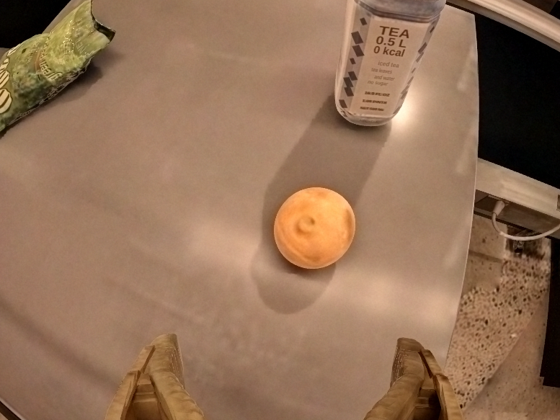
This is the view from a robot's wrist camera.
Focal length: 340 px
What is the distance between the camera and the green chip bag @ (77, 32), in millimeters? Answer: 308 mm.
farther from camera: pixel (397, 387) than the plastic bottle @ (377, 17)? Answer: No.
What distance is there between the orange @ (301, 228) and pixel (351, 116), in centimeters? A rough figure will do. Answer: 12 cm.
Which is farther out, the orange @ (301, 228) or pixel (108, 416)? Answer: The orange @ (301, 228).
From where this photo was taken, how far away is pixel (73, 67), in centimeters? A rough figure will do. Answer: 30 cm.
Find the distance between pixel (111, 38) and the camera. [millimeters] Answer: 309 mm.
